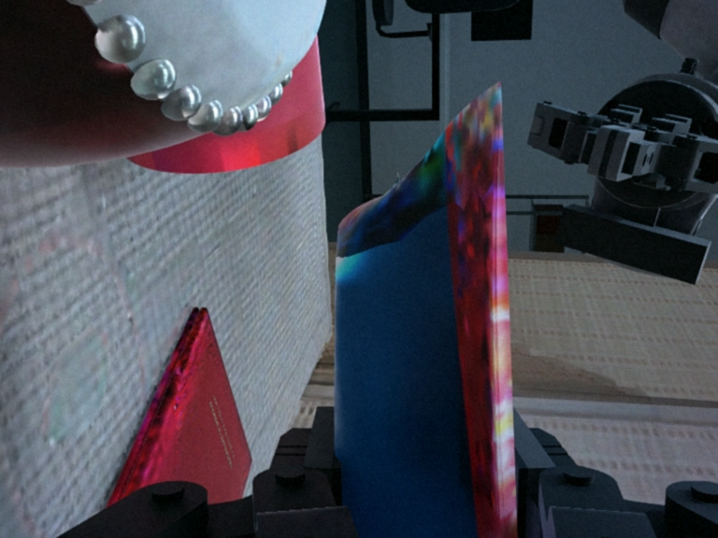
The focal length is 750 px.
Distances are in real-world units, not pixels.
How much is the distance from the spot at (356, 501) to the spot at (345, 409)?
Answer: 16 millimetres.
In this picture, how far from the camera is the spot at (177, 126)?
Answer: 169 millimetres.
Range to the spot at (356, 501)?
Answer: 126 millimetres.
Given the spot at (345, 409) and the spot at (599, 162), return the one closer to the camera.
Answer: The spot at (345, 409).
